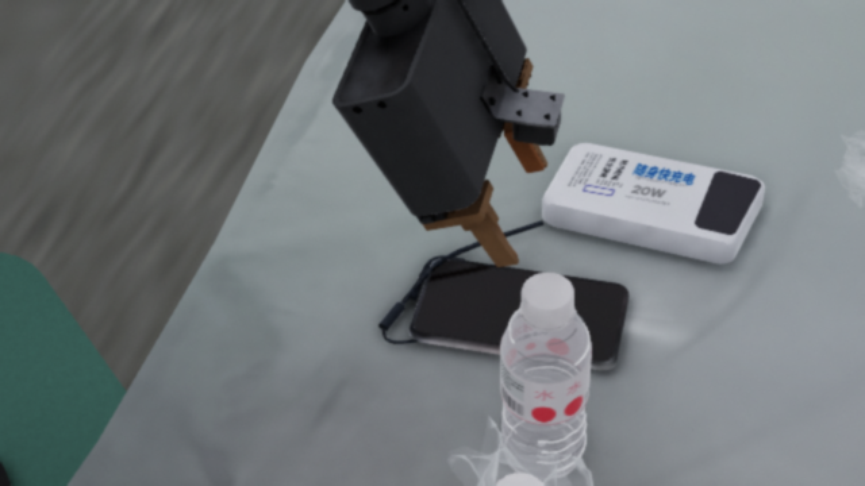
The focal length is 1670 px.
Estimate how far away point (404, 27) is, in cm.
90.1
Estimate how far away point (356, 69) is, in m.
0.898
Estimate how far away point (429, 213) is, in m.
0.925
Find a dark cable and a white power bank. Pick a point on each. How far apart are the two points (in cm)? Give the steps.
Dark cable: pixel (423, 274), depth ≈ 127.1 cm
White power bank: pixel (718, 228), depth ≈ 127.6 cm
Offset in the image plane ≈ 22.8 cm
Depth offset = 127.6 − 127.1 = 0.5 cm
Total distance = √(offset in the image plane² + depth offset²) = √(22.8² + 0.5²) = 22.8 cm
